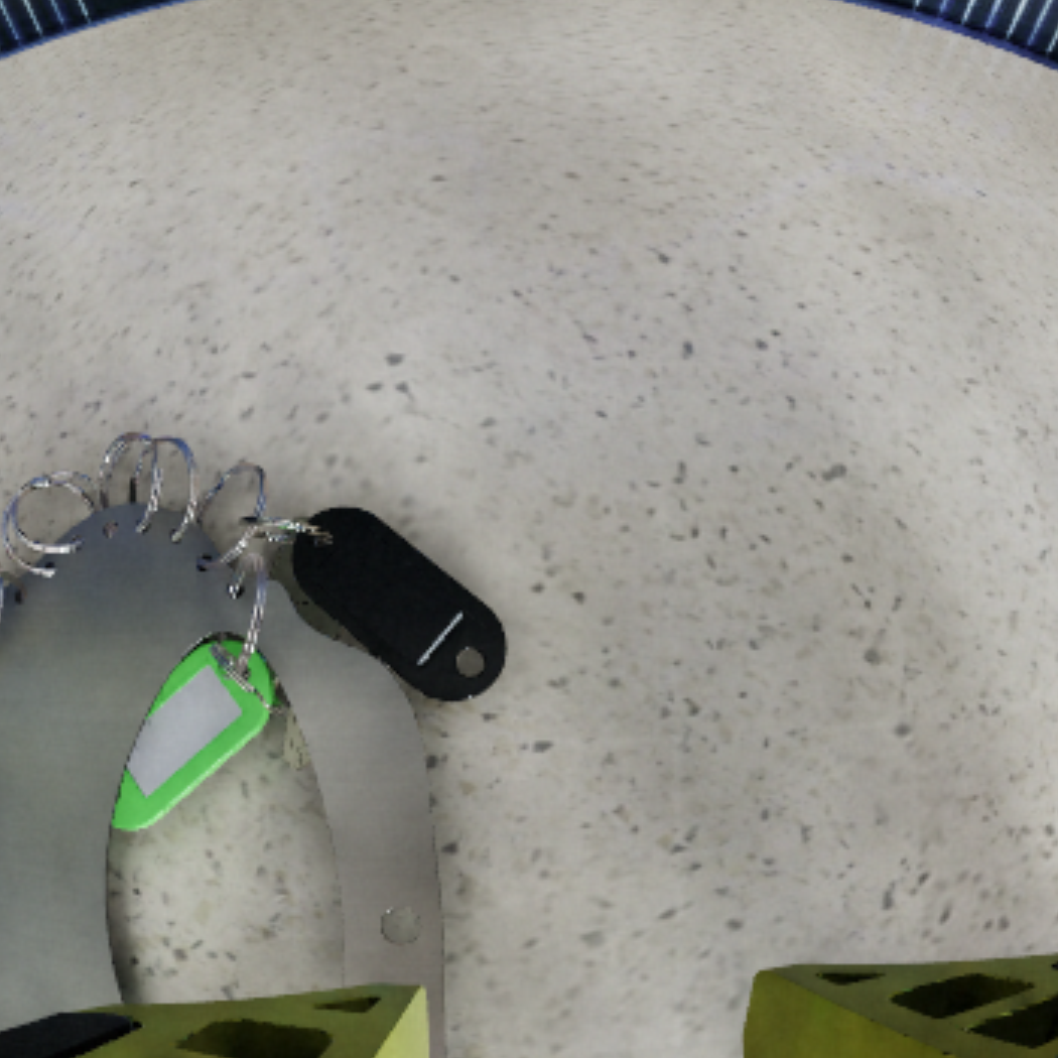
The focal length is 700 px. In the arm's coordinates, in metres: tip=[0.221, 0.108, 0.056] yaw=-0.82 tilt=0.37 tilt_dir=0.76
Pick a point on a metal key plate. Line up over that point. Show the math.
Metal key plate: at (107, 651)
Where the gripper would land: (559, 942)
Error right in the picture ≈ -0.095 m
Error up in the picture ≈ 0.053 m
Picture right, in the arm's axes = (cos(yaw), sin(yaw)) = (cos(-0.82), sin(-0.82)) = (0.682, -0.731)
Picture up, in the arm's axes = (-sin(yaw), cos(yaw)) = (0.731, 0.682)
Move = error right × picture right + error up × picture up = -0.095 × (0.682, -0.731) + 0.053 × (0.731, 0.682) = (-0.026, 0.106) m
New position = tip + move = (0.221, 0.108) + (-0.026, 0.106) = (0.195, 0.214) m
Length of the move = √((-0.026)² + 0.106²) = 0.109 m
Lined up already (within 0.02 m)? 0.109 ≥ 0.02, so no
